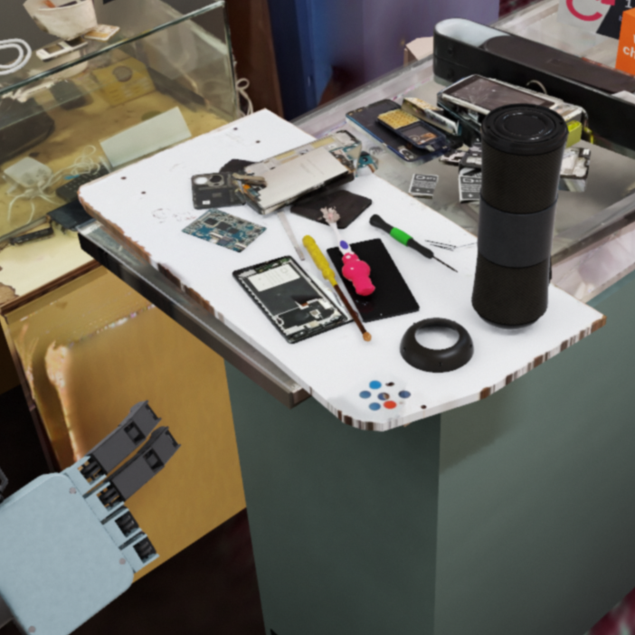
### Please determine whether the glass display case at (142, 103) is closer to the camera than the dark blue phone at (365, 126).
No.

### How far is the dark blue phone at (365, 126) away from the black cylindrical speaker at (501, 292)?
Close to 50 cm.

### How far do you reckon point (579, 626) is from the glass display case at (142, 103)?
Looks like 131 cm.

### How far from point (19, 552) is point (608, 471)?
approx 123 cm

